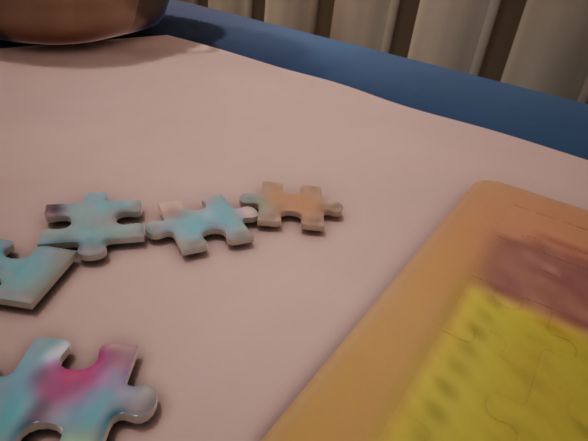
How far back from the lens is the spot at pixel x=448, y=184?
19.3 cm
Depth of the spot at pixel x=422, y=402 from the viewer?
9.2 cm
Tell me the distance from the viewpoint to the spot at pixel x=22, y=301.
10.6 cm
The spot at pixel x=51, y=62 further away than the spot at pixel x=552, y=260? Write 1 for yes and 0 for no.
1
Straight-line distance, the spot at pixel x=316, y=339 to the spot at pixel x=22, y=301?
6.7 cm
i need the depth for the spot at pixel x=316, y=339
11.2 cm
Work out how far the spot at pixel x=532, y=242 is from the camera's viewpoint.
14.8 cm
